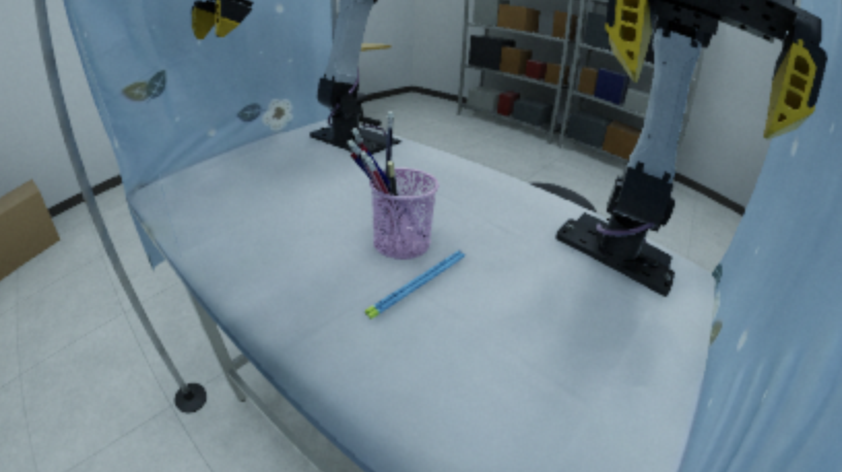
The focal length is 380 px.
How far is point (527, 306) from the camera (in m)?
0.44
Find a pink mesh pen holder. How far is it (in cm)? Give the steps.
Position in the image: (401, 250)
Endpoints: (404, 166), (404, 259)
Size in pixels = 259 - 166 = 93 px
Real size: about 12.8 cm
Depth = focal length * real size / size in pixels = 380 * 12.8 / 93 = 52.3 cm
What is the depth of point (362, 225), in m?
0.57
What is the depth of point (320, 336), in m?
0.40
